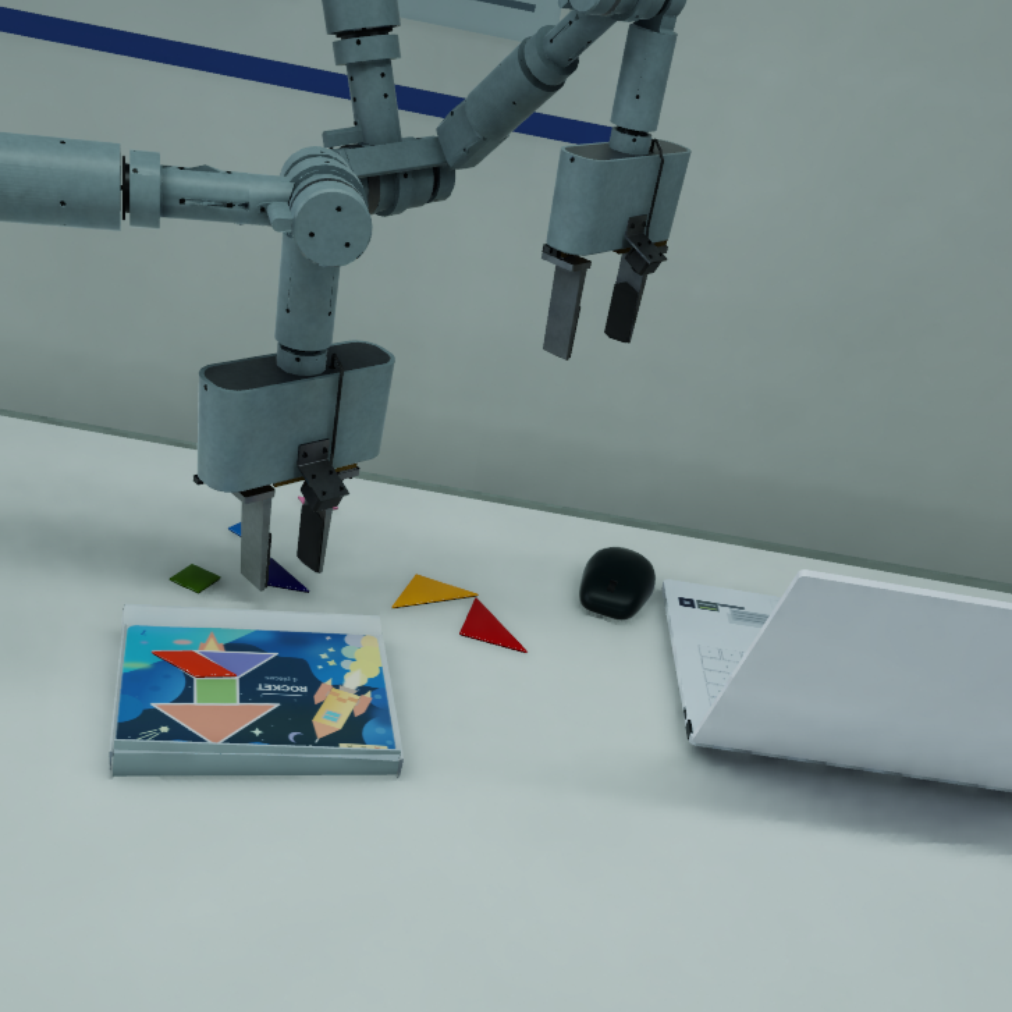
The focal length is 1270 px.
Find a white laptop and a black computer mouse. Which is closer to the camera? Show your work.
White laptop: at (982, 670), depth ~ 83.5 cm
Black computer mouse: at (614, 575), depth ~ 111.3 cm
Compare the depths: 83.5 < 111.3
Answer: white laptop
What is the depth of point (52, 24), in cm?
219.4
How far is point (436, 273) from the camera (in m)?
2.423
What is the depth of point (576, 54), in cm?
110.7
